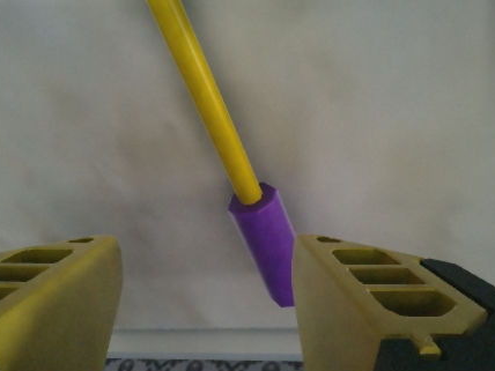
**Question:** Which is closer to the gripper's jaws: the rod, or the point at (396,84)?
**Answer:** the rod

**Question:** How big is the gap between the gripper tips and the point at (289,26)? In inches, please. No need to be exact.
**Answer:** 3 inches

